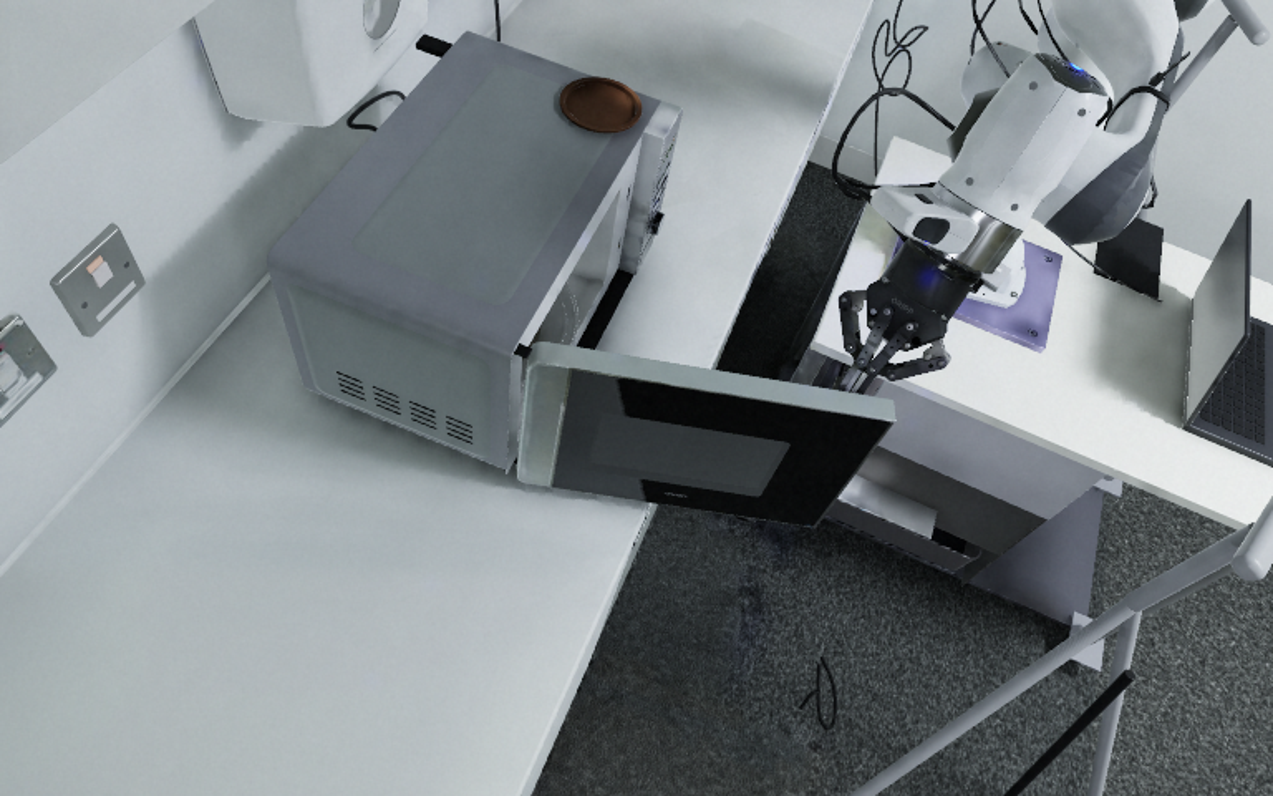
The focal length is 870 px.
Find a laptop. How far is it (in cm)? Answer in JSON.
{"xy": [1215, 373], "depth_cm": 138.6}
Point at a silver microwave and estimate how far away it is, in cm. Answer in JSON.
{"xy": [534, 208], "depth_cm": 93.4}
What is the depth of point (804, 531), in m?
2.086
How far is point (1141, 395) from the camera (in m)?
1.517
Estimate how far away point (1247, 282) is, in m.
1.363
